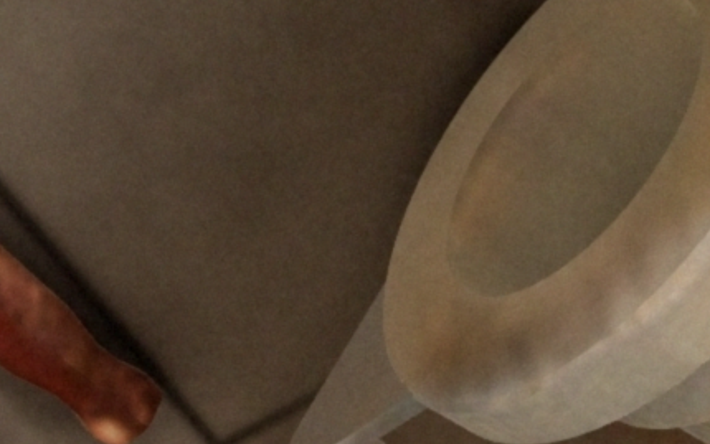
| pixel (58,355) distance from lens (meters) | 0.202 |
| the white pump housing at (568,273)–pixel (387,319) distance (meters) | 0.045 |
| the white pump housing at (568,273) depth (from camera) (meters) | 0.139 |
| pixel (83,271) camera depth (meters) | 0.214 |
| pixel (387,319) distance to camera (meters) | 0.178 |
| pixel (207,134) distance to camera (meters) | 0.204 |
